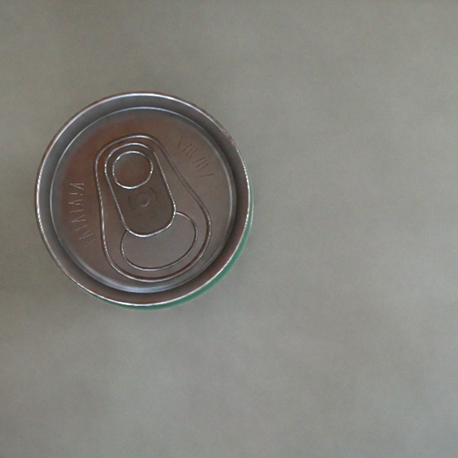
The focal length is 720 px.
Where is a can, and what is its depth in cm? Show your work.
Position in the image: (165, 229)
Edges: (65, 122), (222, 279)
Size in the image = √((222 − 65)² + (279 − 122)²) = 222 px
Actual size ≈ 5.5 cm
Depth = focal length × actual size ÷ size in the image = 720 × 5.5 ÷ 222 = 17.8 cm
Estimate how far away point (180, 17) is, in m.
0.29
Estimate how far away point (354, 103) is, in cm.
28.6
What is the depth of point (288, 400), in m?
0.28
